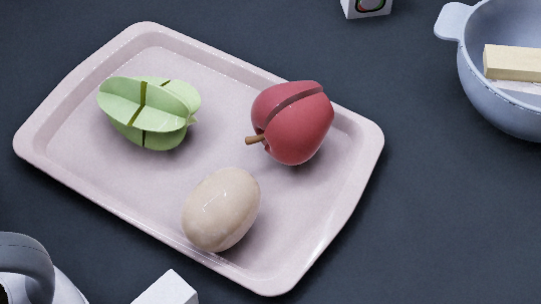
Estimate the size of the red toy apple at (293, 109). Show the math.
Physical size ≈ 5.5 cm
Opposite edges: (270, 156), (308, 80)
Apparent size = sqrt((308 - 270)^2 + (156 - 80)^2) = 85 px
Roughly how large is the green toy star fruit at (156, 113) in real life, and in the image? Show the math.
Physical size ≈ 6.5 cm
Opposite edges: (99, 106), (196, 118)
Apparent size = sqrt((196 - 99)^2 + (118 - 106)^2) = 98 px
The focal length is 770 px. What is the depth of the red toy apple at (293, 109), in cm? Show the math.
Depth = focal length * physical size / apparent size = 770 * 5.5 / 85 = 49.8 cm
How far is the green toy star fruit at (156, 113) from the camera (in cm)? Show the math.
Depth = focal length * physical size / apparent size = 770 * 6.5 / 98 = 51.1 cm
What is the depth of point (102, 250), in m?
0.472
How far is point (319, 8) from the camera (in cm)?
62.4
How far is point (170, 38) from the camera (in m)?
0.584
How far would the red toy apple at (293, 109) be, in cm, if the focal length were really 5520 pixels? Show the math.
Depth = focal length * physical size / apparent size = 5520 * 5.5 / 85 = 357.2 cm
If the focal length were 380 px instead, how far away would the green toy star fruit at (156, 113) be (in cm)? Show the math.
Depth = focal length * physical size / apparent size = 380 * 6.5 / 98 = 25.2 cm
